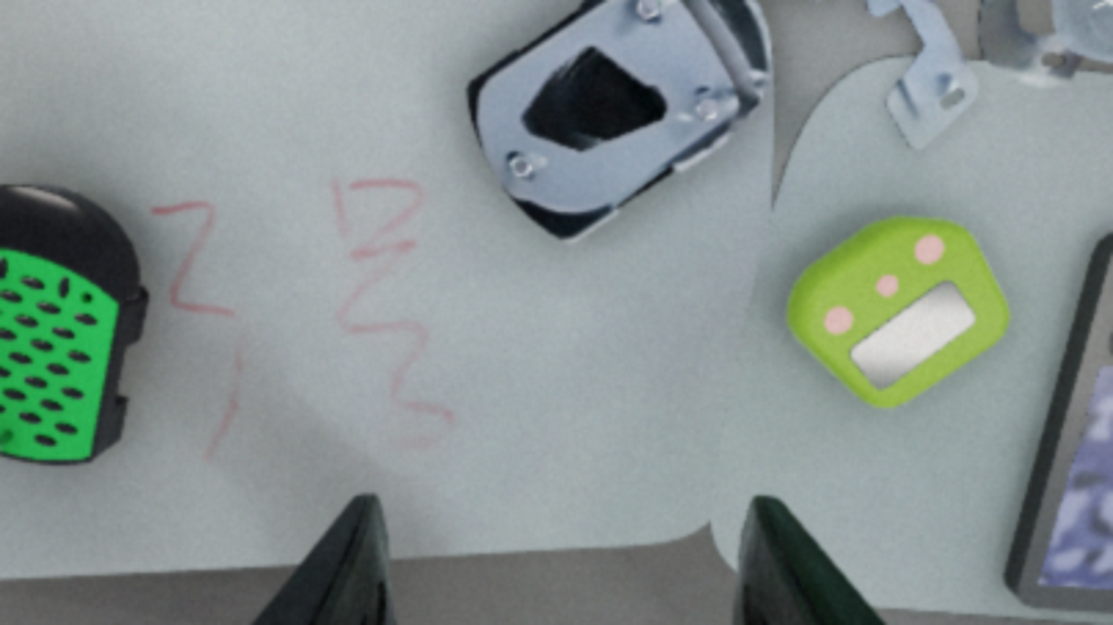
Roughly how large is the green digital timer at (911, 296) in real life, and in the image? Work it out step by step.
True size ≈ 6.8 cm
Endpoints: (818, 359), (980, 251)
Apparent size = √((980 - 818)² + (359 - 251)²) = 195 px
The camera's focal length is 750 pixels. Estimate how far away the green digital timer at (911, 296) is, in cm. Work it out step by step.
Distance from the camera = focal length · true size / apparent size = 750 · 6.8 / 195 = 26.2 cm
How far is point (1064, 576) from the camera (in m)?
0.32
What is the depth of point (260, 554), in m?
0.33
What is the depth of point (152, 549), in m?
0.33
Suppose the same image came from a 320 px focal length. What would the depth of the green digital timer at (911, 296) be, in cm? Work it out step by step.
Distance from the camera = focal length · true size / apparent size = 320 · 6.8 / 195 = 11.2 cm
